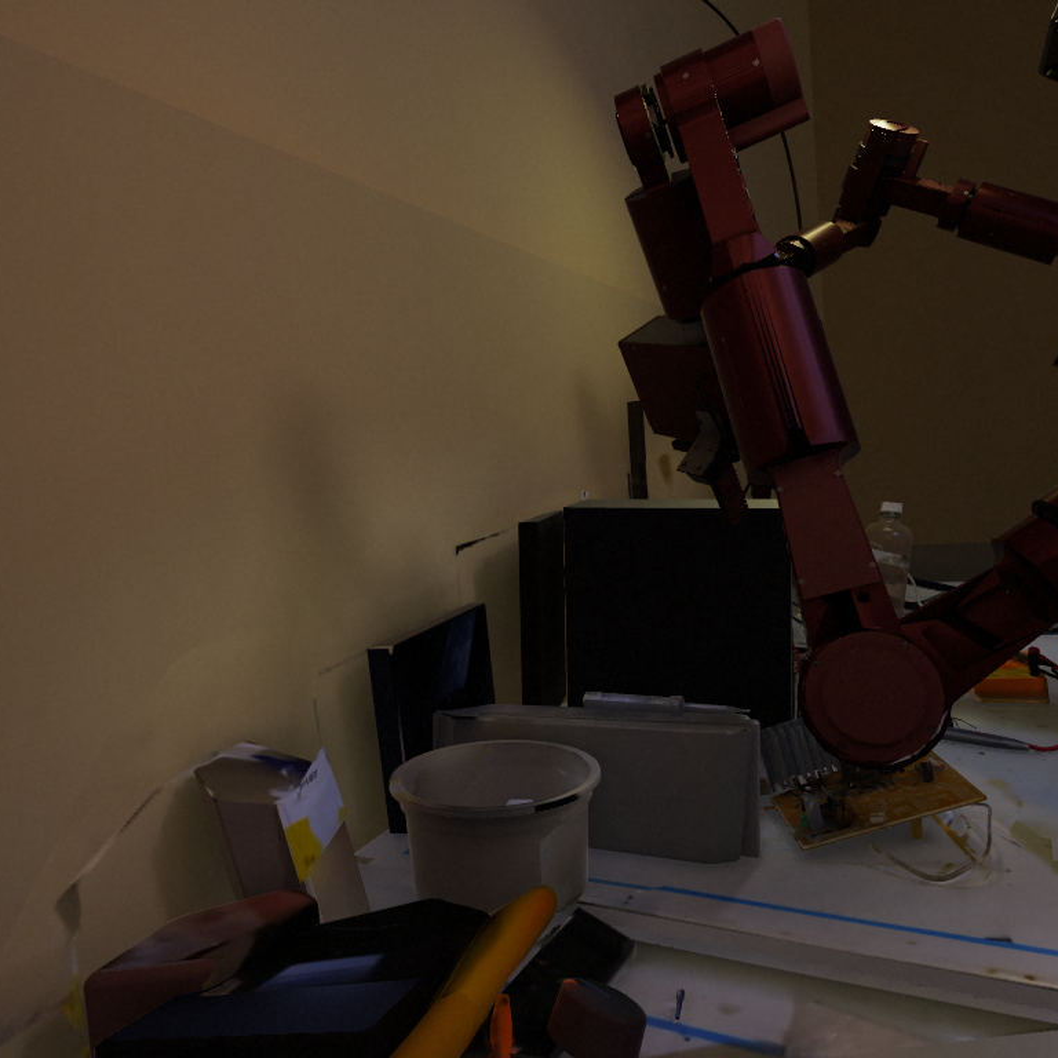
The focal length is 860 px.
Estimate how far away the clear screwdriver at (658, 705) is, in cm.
69.5
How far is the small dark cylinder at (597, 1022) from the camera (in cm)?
42.5
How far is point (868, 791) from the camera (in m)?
0.669
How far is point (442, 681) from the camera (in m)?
0.780
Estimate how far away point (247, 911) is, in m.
0.510
